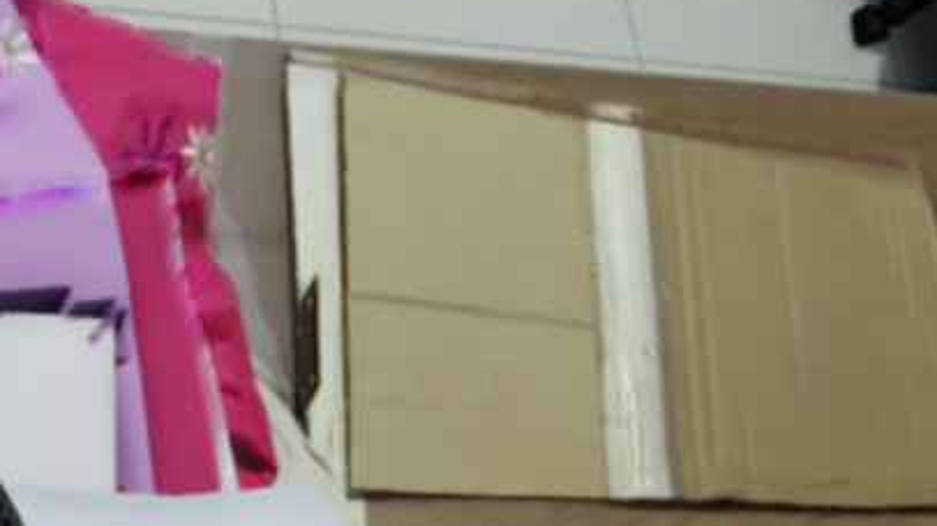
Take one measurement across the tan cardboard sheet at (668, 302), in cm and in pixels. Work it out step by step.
Physical span ~ 18.7 cm
Edges: (662, 498), (674, 136)
Span in pixels = sqrt((674 - 662)**2 + (498 - 136)**2) = 362 px
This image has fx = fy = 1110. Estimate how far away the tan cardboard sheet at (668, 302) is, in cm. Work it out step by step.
Depth = focal length * physical span / span in pixels = 1110 * 18.7 / 362 = 57.3 cm
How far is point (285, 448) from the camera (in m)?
0.44
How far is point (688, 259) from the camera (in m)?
0.56
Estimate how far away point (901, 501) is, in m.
0.59
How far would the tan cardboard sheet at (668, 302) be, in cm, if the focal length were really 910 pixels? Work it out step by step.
Depth = focal length * physical span / span in pixels = 910 * 18.7 / 362 = 47.0 cm
